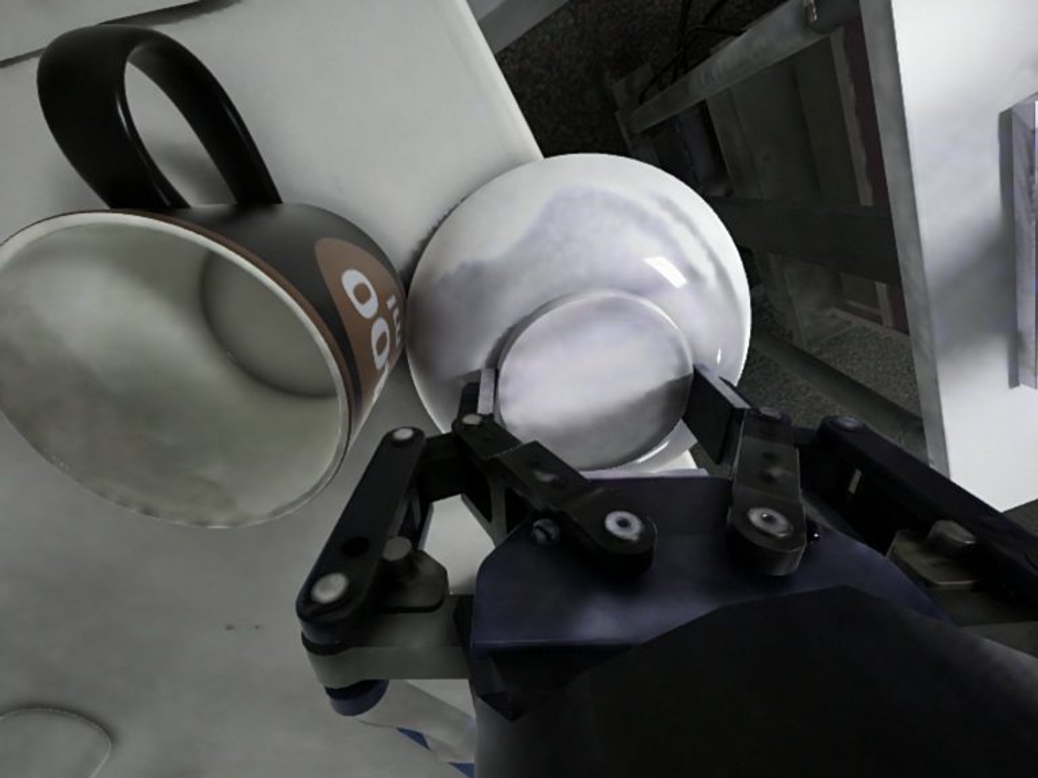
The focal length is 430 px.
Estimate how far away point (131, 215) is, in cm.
9.2
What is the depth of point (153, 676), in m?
0.304
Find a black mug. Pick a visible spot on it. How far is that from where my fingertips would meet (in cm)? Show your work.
Where the fingertips would meet: at (587, 380), depth ≈ 17.3 cm
Black mug: at (298, 303), depth ≈ 10.2 cm
Ahead = object depth − fingertip depth = 10.2 − 17.3 = -7.1 cm
Right of the fingertips ≈ -8.1 cm
Down from the fingertips ≈ -1.7 cm
Total distance = √(ahead² + right² + down²) = √((-7.1)² + (-8.1)² + (-1.7)²) = 10.9 cm
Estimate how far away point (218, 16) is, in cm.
14.8
